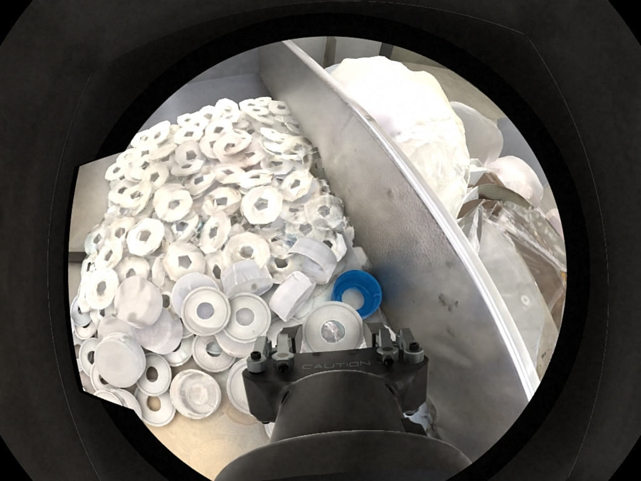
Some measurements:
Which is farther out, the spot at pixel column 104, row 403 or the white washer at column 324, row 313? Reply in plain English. Looks like the white washer at column 324, row 313.
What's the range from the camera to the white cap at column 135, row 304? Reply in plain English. Close to 21.7 cm.
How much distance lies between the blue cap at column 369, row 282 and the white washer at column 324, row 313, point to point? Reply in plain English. That's roughly 11.3 cm.
